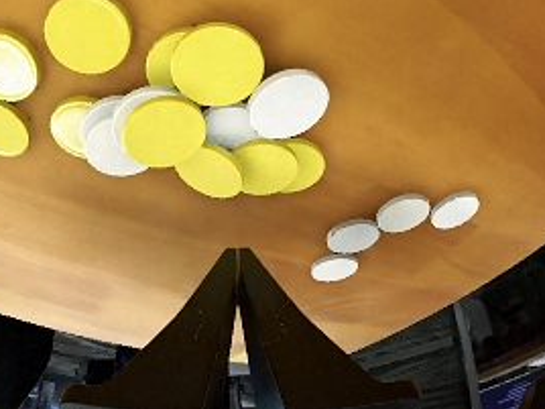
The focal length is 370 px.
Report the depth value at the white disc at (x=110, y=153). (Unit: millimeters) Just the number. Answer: 129
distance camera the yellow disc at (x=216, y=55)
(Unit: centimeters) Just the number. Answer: 10.6
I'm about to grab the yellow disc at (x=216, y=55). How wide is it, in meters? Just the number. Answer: 0.028
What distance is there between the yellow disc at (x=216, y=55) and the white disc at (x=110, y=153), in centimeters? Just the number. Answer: 5.3
